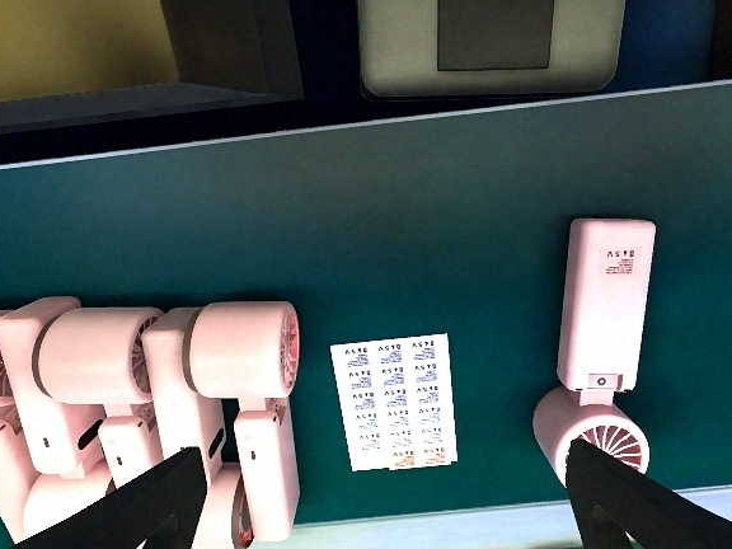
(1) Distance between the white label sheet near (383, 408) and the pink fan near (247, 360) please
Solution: Approximately 122 mm
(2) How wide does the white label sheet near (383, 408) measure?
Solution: Approximately 83 mm
